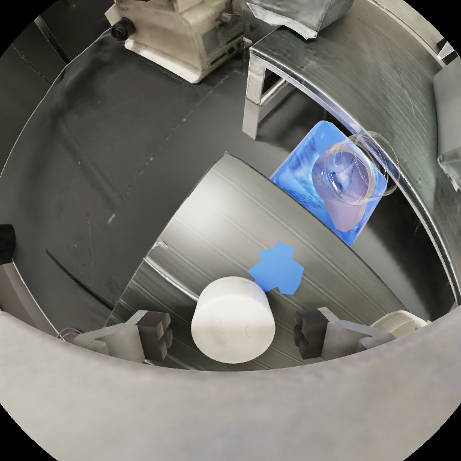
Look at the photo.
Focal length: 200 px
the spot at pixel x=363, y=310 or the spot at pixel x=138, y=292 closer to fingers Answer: the spot at pixel x=138, y=292
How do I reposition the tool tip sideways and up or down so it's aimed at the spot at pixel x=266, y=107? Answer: Jog 1.9 inches to the right and 8.2 inches up.
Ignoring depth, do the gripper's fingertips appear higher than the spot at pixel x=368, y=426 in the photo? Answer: Yes.
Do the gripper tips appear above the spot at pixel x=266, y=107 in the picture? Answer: No.
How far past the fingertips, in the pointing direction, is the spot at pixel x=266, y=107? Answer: 6.5 inches from the fingertips.
